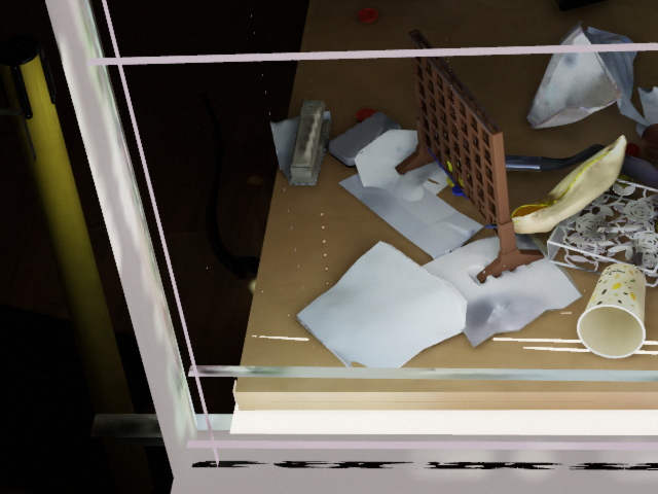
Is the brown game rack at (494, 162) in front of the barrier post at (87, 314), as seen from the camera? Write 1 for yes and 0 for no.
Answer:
1
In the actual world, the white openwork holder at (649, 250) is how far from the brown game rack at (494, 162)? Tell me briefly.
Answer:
approx 0.26 meters
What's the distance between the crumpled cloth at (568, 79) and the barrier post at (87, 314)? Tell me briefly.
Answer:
About 0.83 meters, straight-line.
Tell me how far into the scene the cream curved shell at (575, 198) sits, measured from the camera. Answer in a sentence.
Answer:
Its depth is about 2.95 meters.
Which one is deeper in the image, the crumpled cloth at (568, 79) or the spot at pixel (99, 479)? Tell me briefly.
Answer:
The spot at pixel (99, 479), I'd say.
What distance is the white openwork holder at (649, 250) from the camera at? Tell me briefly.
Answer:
About 2.92 meters from the camera.
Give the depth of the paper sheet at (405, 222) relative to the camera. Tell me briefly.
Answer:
Roughly 3.06 meters from the viewpoint.
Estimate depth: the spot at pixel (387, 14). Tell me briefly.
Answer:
3.42 meters, roughly.
